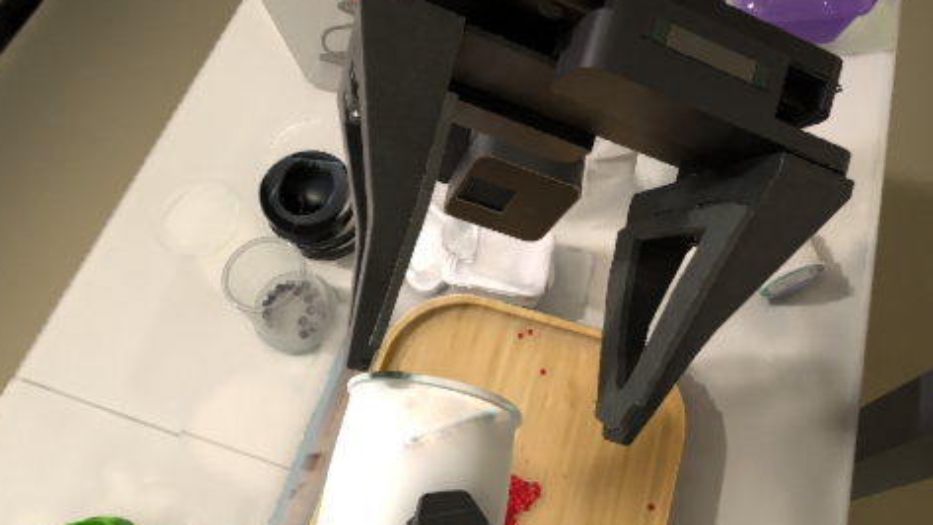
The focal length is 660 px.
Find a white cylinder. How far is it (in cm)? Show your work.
Position in the image: (389, 413)
Edge pixels: (331, 460), (508, 495)
Size in the image = √((508 - 331)² + (495 - 460)²) = 180 px
Real size ≈ 4.5 cm
Depth = focal length · real size / size in the image = 660 · 4.5 / 180 = 16.5 cm
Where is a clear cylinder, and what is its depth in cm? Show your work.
Position in the image: (249, 269)
Edge pixels: (240, 247), (319, 341)
Size in the image = √((319 - 240)² + (341 - 247)²) = 123 px
Real size ≈ 9.1 cm
Depth = focal length · real size / size in the image = 660 · 9.1 / 123 = 48.8 cm
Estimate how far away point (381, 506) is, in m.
0.150
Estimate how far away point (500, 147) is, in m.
0.221
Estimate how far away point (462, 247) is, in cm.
48.5
